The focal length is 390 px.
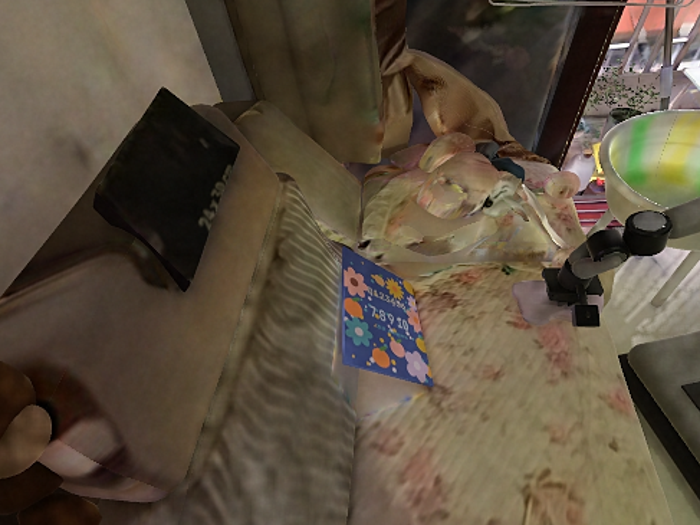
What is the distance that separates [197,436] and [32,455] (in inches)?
8.01

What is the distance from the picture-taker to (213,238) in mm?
620

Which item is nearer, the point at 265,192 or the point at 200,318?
the point at 200,318

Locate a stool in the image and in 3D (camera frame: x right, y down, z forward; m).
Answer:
(677, 274), at (1.009, 0.039, 1.262)

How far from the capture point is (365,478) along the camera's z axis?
77.1 centimetres

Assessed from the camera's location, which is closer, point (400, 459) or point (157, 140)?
point (157, 140)

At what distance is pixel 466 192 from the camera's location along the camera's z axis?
0.970m

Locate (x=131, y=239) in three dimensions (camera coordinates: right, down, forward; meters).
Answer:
(-0.296, -0.030, 0.516)

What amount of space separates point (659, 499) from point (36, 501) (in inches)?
37.34

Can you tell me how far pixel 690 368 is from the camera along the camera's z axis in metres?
1.054

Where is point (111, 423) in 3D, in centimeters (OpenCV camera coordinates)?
(-26.0, 17.5, 40.9)

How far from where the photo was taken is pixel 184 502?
0.472 metres

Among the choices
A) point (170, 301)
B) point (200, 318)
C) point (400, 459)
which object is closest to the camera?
point (170, 301)

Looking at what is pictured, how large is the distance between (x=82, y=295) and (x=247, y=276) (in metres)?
0.255

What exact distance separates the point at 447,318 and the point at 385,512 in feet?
1.467

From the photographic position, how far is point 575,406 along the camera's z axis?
0.810 m

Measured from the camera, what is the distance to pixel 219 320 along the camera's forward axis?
23.08 inches

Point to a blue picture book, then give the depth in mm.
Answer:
[372,292], 907 mm

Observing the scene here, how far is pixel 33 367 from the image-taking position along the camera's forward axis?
39.3 centimetres

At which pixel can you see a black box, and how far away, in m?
[171, 173], 0.594 m
